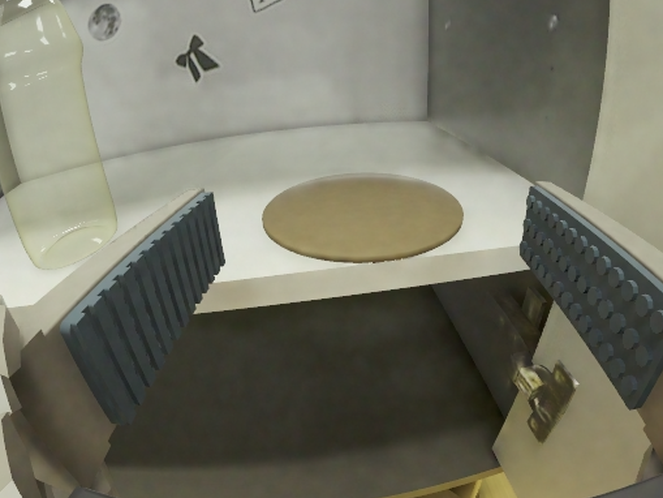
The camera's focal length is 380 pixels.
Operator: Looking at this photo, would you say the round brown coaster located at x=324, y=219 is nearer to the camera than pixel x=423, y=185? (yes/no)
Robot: Yes.
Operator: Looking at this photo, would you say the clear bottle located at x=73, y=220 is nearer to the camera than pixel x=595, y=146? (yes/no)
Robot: No.
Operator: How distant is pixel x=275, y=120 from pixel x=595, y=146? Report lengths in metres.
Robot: 0.312 metres.
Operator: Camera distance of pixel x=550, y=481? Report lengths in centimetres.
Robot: 16.8 centimetres.
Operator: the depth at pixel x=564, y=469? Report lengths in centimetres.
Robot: 15.6 centimetres.
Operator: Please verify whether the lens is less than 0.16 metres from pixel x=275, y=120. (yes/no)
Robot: No.
